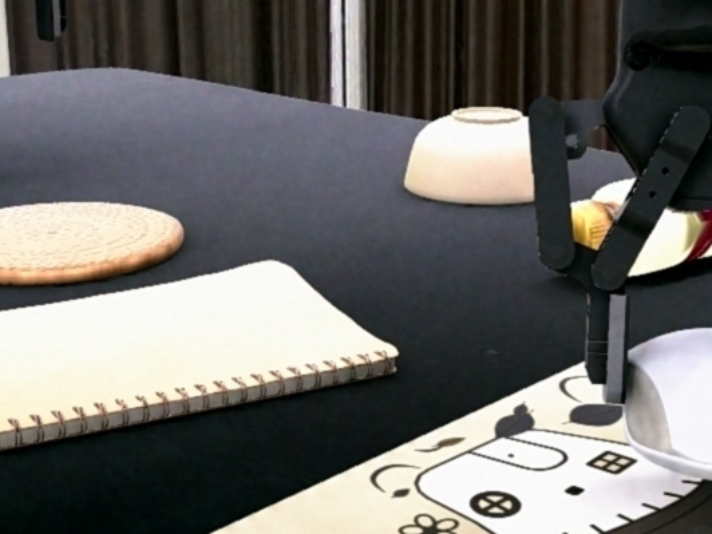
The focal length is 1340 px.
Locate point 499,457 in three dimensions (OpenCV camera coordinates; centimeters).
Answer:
(5.6, 7.3, 51.7)

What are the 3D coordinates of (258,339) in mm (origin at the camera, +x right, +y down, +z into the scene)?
(-45, 34, 633)

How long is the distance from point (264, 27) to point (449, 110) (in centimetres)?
28.1

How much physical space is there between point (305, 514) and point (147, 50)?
142.1cm

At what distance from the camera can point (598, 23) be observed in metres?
1.598

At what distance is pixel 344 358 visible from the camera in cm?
60.8

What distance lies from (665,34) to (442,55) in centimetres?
133.9

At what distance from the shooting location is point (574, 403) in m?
0.566

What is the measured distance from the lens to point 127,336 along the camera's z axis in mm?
640

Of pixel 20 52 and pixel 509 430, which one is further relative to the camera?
pixel 20 52

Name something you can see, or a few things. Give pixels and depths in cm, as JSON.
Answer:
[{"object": "coaster", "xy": [110, 242], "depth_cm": 79.4}]

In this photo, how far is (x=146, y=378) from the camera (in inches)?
23.21

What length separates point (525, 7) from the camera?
5.438 feet

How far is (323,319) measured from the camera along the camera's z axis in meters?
0.658

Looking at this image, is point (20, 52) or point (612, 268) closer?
point (612, 268)

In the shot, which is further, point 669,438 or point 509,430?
point 509,430

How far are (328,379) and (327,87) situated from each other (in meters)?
1.301

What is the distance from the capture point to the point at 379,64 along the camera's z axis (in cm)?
182.7
